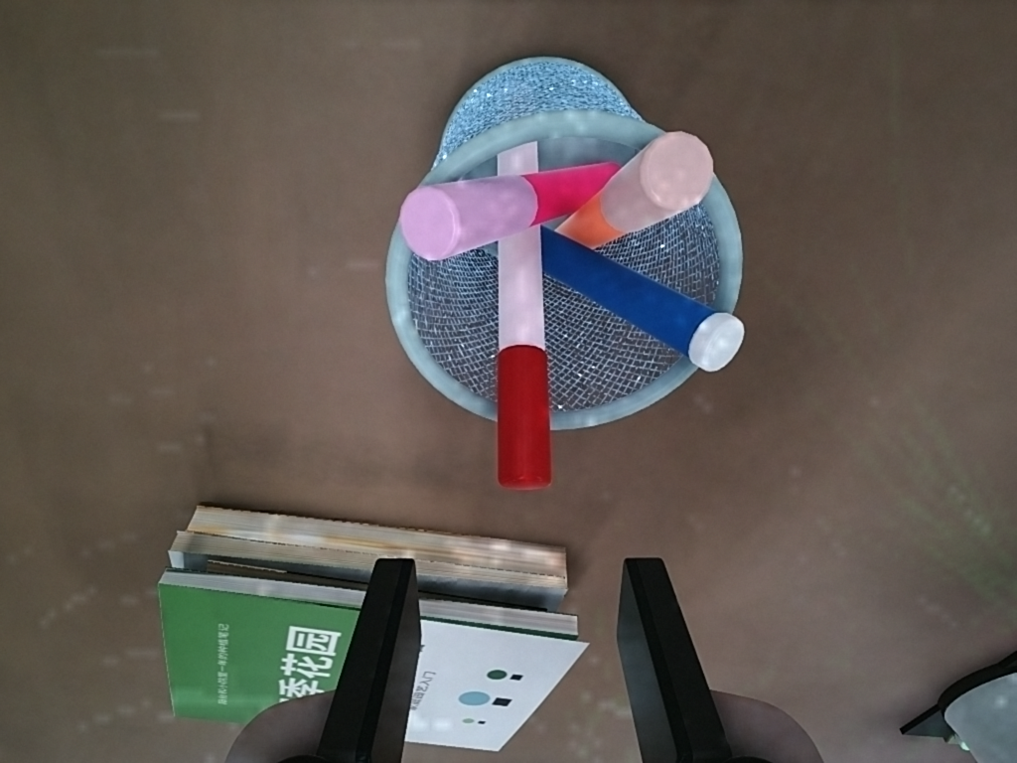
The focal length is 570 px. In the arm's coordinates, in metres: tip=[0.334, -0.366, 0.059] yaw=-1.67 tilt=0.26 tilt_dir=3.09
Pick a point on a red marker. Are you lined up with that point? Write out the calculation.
Red marker: at (520, 316)
Spot straight below the gripper: (513, 402)
Gap right in the image ≈ 0.003 m
Gap up in the image ≈ 0.014 m
Image right, in the arm's axes = (cos(yaw), sin(yaw)) = (cos(-1.67), sin(-1.67)) = (-0.099, -0.995)
Image up, in the arm's axes = (-sin(yaw), cos(yaw)) = (0.995, -0.099)
Move = gap right · image right + gap up · image up = 0.003 · (-0.099, -0.995) + 0.014 · (0.995, -0.099) = (0.014, -0.004) m
New position = tip + move = (0.334, -0.366) + (0.014, -0.004) = (0.348, -0.370) m
Distance to move = √(0.014² + (-0.004)²) = 0.015 m
Lined up (within 0.02 m)? 0.015 < 0.02, so yes
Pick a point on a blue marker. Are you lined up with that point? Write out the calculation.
Blue marker: at (576, 266)
Spot straight below the gripper: (513, 402)
Gap right in the image ≈ 0.020 m
Gap up in the image ≈ 0.022 m
Image right, in the arm's axes = (cos(yaw), sin(yaw)) = (cos(-1.67), sin(-1.67)) = (-0.099, -0.995)
Image up, in the arm's axes = (-sin(yaw), cos(yaw)) = (0.995, -0.099)
Move = gap right · image right + gap up · image up = 0.020 · (-0.099, -0.995) + 0.022 · (0.995, -0.099) = (0.020, -0.022) m
New position = tip + move = (0.334, -0.366) + (0.020, -0.022) = (0.354, -0.388) m
Distance to move = √(0.020² + (-0.022)²) = 0.030 m
Lined up (within 0.02 m)? 0.030 ≥ 0.02, so no
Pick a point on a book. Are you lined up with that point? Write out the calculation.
Book: at (295, 556)
Spot straight below the gripper: (513, 402)
Gap right in the image ≈ -0.126 m
Gap up in the image ≈ -0.184 m
Image right, in the arm's axes = (cos(yaw), sin(yaw)) = (cos(-1.67), sin(-1.67)) = (-0.099, -0.995)
Image up, in the arm's axes = (-sin(yaw), cos(yaw)) = (0.995, -0.099)
Move = gap right · image right + gap up · image up = -0.126 · (-0.099, -0.995) + (-0.184) · (0.995, -0.099) = (-0.171, 0.144) m
New position = tip + move = (0.334, -0.366) + (-0.171, 0.144) = (0.163, -0.222) m
Distance to move = √((-0.171)² + 0.144²) = 0.224 m
Lined up (within 0.02 m)? 0.224 ≥ 0.02, so no
